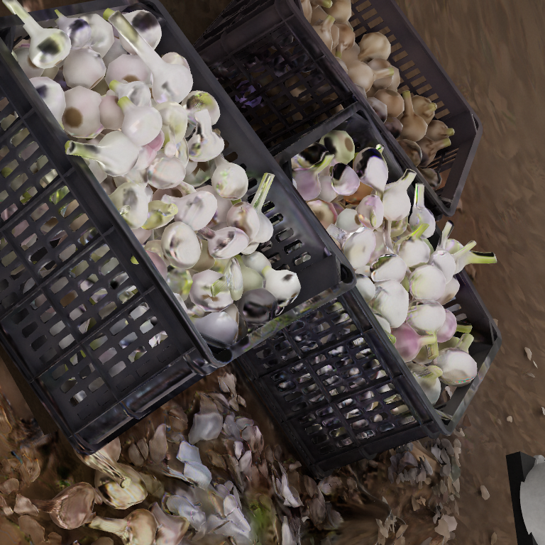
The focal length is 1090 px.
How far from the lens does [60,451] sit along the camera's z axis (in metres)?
1.231

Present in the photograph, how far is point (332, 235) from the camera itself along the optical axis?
1444mm

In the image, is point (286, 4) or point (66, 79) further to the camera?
point (286, 4)

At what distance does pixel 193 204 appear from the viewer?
114.6 centimetres

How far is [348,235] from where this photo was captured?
4.695 ft

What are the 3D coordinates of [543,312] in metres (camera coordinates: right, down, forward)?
(0.583, 0.086, 2.359)

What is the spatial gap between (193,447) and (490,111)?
1450 mm

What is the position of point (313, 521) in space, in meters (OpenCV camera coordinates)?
(0.055, 0.337, 1.485)

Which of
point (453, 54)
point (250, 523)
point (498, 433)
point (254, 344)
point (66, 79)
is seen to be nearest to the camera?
point (254, 344)

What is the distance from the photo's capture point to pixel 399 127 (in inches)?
68.79

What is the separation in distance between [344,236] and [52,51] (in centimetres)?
49.5

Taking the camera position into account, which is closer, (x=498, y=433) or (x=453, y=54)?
(x=498, y=433)

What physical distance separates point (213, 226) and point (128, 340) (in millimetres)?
186

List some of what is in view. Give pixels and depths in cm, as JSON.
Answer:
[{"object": "black plastic crate", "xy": [321, 282], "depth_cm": 125.6}, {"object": "garlic bulb", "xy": [45, 45], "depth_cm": 108.8}]

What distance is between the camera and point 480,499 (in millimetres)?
1868

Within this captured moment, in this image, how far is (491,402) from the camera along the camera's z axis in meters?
2.032

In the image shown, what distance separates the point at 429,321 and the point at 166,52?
0.520 metres

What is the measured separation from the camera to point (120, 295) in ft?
3.645
